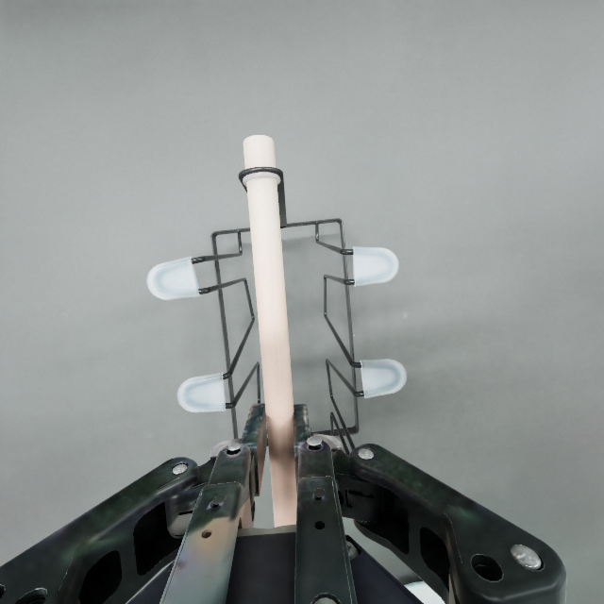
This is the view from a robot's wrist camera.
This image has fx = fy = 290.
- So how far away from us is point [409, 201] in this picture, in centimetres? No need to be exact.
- 35 centimetres
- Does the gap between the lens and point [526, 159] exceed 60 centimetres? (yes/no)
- No
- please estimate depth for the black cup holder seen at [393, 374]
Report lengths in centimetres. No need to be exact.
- 16 centimetres
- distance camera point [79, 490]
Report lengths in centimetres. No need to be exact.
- 37 centimetres
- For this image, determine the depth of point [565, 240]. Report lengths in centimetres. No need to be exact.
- 36 centimetres
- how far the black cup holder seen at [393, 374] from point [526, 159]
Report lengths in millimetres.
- 352 millimetres
